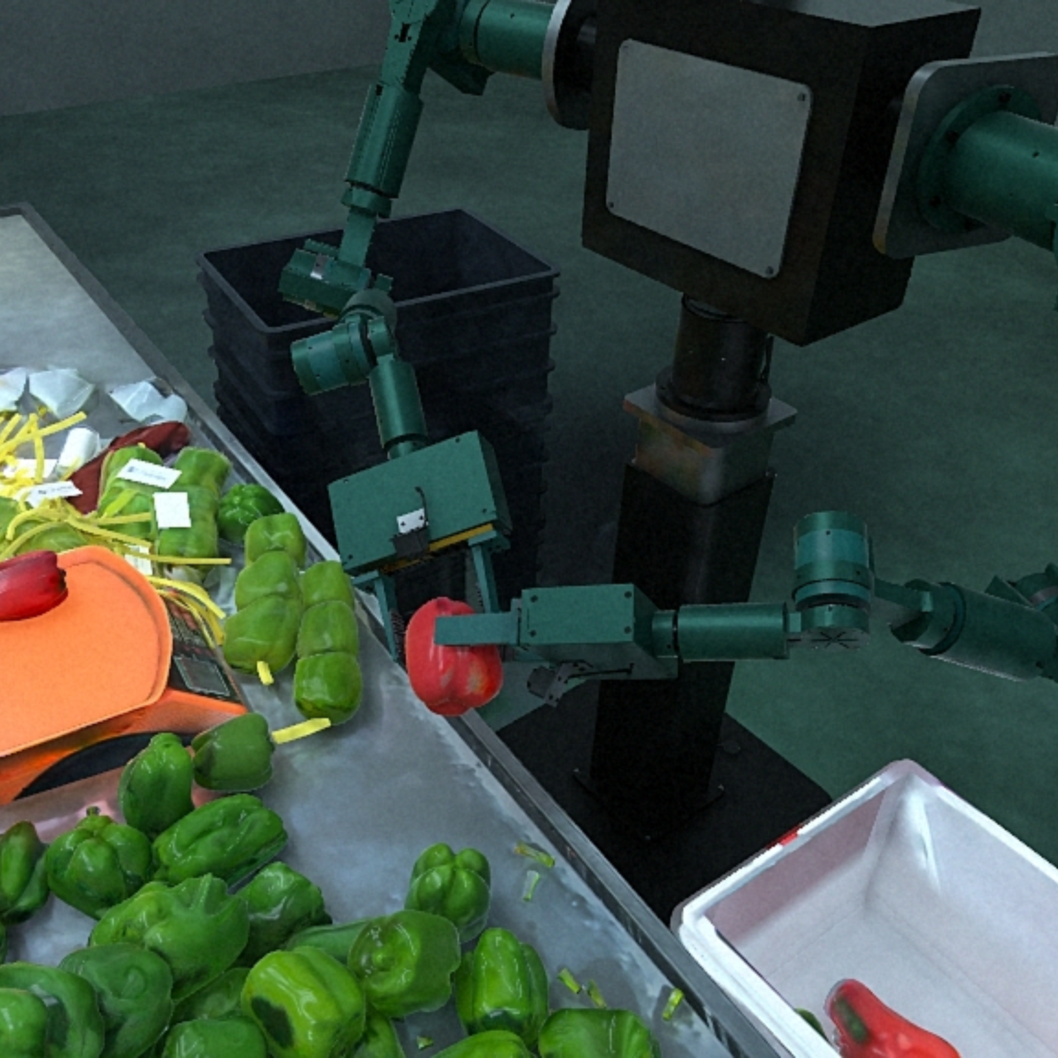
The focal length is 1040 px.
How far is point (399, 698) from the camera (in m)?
1.206
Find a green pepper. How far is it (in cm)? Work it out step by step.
Position in the image: (331, 1003)
Opposite edges: (240, 1001), (365, 1001)
Size in the image = 365 - 240 = 125 px
Real size ≈ 9.7 cm
Depth = focal length · real size / size in the image = 1040 · 9.7 / 125 = 80.7 cm
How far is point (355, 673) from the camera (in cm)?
116.2
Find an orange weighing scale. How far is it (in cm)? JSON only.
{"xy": [68, 656], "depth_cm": 110.7}
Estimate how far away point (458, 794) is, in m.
1.096
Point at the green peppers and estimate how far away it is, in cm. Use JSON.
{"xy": [318, 684], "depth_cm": 113.2}
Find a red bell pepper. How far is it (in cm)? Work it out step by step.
Position in the image: (467, 671)
Opposite edges: (423, 606), (474, 707)
Size in the image = √((474 - 423)² + (707 - 606)²) = 113 px
Real size ≈ 9.5 cm
Depth = focal length · real size / size in the image = 1040 · 9.5 / 113 = 87.4 cm
